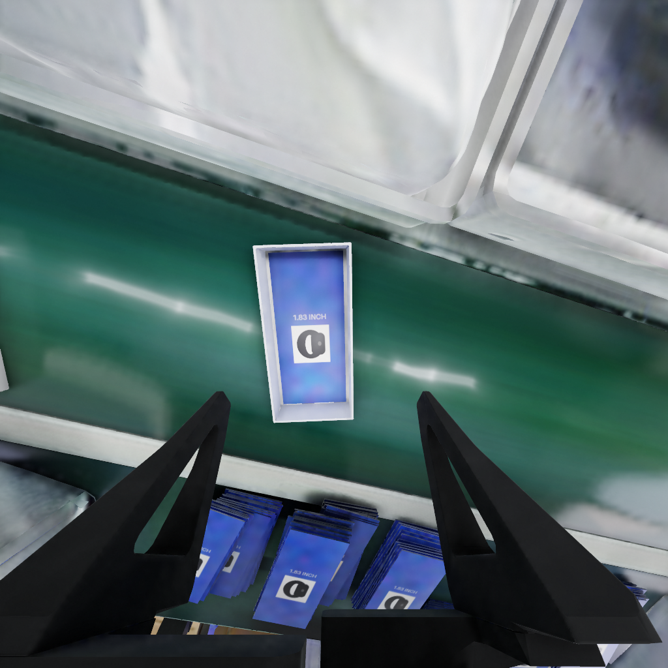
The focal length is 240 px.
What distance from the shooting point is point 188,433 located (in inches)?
3.60

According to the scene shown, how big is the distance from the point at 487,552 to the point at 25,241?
355 millimetres

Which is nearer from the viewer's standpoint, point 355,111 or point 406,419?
point 355,111

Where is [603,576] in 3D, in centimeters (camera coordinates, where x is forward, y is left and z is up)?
(5.4, -6.2, -5.6)

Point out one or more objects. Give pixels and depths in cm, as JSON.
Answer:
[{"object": "blue card", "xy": [308, 327], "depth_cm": 20.4}, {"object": "plastic bin", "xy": [510, 66], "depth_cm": 11.3}, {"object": "white tray", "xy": [344, 414], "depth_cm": 20.7}]

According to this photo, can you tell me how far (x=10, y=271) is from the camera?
19.1 cm

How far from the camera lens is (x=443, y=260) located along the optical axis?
196mm

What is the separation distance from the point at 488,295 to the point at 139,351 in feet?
1.03

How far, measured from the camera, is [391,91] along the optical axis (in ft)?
0.33

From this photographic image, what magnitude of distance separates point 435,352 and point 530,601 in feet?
0.57

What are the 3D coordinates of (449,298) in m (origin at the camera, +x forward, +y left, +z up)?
(0.205, -0.101, 0.031)

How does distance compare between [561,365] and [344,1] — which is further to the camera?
[561,365]

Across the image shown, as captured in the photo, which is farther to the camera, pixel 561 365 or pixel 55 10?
pixel 561 365

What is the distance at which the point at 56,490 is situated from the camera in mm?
236

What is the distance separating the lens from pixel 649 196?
161 millimetres

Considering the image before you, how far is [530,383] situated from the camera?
0.750 ft

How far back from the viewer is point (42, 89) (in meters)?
0.11

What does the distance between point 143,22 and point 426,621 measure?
0.25 meters
